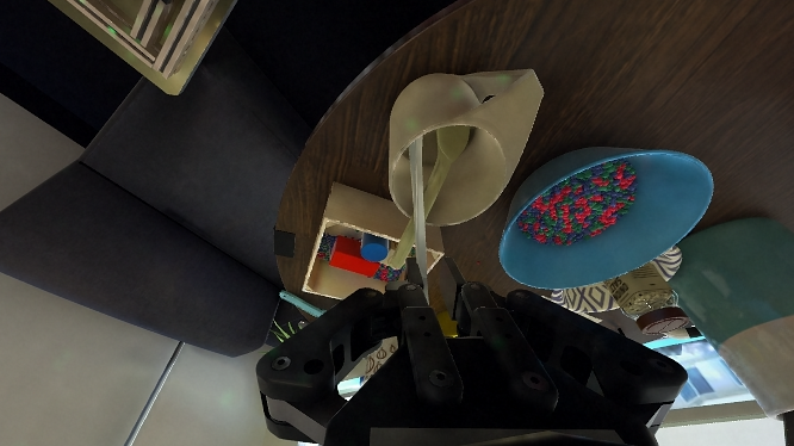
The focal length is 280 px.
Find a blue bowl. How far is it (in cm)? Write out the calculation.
Location: (665, 220)
Edge pixels: (506, 217), (702, 217)
Size in pixels = 702 - 506 = 196 px
Actual size ≈ 17.7 cm
Depth = focal length · actual size / size in pixels = 280 · 17.7 / 196 = 25.3 cm
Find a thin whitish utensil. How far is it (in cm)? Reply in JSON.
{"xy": [420, 240], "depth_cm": 16.7}
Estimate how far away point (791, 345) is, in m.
0.263
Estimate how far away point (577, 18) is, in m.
0.200
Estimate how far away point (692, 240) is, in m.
0.348
